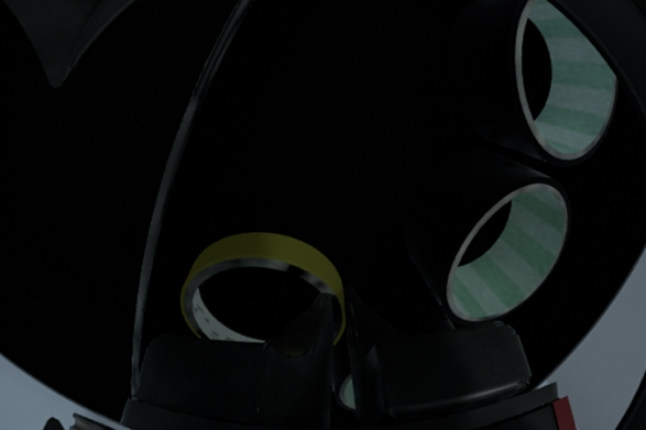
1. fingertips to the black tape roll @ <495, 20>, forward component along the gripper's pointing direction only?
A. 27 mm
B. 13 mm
A.
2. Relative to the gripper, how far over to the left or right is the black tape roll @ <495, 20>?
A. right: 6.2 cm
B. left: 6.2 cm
A.
